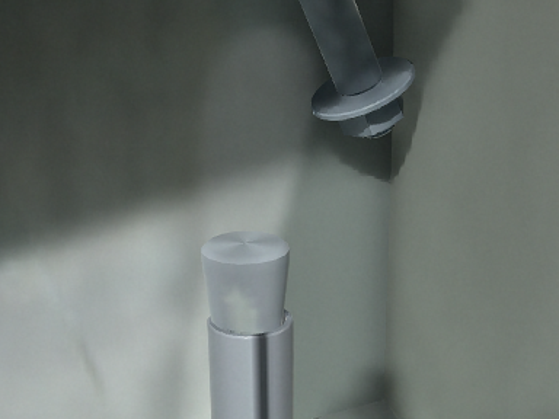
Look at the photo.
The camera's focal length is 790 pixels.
| camera-to-pixel 492,28 distance (cm) | 13.3 |
| camera-to-pixel 452,134 distance (cm) | 15.3 |
| camera-to-pixel 550,2 distance (cm) | 11.6 |
| camera-to-pixel 185,200 distance (cm) | 17.0 |
| camera-to-pixel 47,384 distance (cm) | 17.4 |
| camera-to-pixel 414,120 distance (cm) | 16.9 |
